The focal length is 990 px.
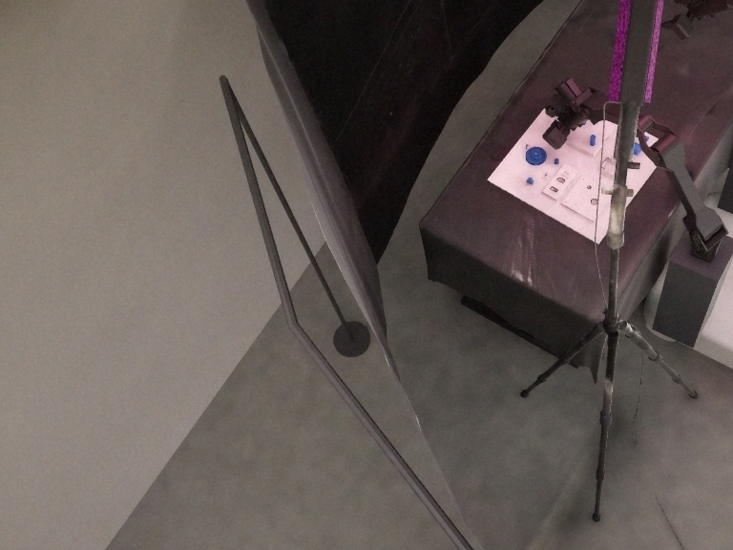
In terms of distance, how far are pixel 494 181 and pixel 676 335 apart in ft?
2.618

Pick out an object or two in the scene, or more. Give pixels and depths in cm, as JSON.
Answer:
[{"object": "light stand", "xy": [636, 92], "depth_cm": 225.3}]

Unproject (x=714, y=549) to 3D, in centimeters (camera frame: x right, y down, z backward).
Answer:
(109.6, 86.4, -313.0)

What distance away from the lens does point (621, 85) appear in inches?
88.97

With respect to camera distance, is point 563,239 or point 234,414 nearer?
point 563,239

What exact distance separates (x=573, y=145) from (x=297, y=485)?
1491 mm

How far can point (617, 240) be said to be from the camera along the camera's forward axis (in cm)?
219.5

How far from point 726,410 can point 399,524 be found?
115.5cm

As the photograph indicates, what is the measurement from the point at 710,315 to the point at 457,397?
88.6cm

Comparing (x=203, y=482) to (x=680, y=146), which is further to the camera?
(x=203, y=482)

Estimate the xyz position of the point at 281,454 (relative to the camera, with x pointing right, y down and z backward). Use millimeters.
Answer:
(-303, 638, -3491)

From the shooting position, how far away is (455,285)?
3112 millimetres

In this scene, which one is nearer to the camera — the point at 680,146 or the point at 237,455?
the point at 680,146

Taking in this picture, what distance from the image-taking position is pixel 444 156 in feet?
12.770

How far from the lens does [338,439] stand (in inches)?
137.00

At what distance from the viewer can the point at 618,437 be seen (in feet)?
10.904

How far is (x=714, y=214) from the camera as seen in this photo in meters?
2.632

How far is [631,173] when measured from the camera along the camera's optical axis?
2.887 meters
